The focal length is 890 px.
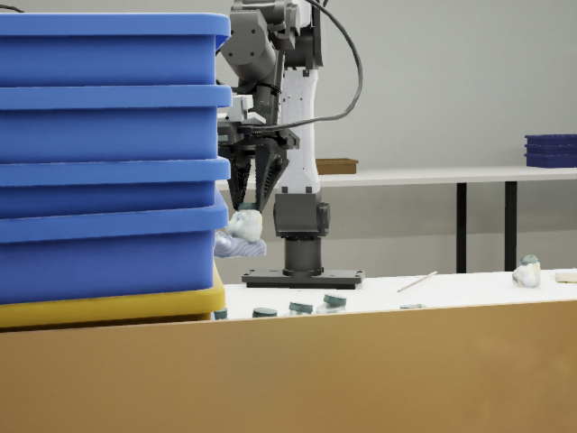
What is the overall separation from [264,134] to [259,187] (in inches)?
2.54

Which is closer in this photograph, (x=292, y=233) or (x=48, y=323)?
(x=48, y=323)

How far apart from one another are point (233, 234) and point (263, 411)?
511mm

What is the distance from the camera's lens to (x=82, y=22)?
0.577m

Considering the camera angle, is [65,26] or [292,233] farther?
[292,233]

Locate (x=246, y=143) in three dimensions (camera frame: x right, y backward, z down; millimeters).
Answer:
(-51, -1096, -89)

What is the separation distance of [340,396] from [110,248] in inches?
7.34

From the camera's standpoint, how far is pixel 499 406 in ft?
2.083

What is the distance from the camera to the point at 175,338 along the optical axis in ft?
1.926

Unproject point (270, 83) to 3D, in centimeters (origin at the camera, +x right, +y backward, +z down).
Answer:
(-2.2, -112.1, -16.7)

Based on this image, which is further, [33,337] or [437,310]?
[437,310]

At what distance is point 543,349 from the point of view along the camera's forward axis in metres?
0.637

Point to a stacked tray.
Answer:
(143, 112)

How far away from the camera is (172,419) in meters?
0.593

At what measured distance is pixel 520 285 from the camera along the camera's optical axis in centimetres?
142.9

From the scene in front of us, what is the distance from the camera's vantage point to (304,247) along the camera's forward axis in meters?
1.448

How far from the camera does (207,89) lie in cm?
59.5

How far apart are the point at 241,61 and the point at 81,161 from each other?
0.482m
